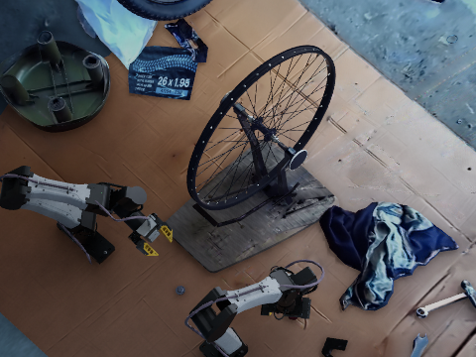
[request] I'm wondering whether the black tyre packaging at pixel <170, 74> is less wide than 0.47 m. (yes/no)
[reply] yes
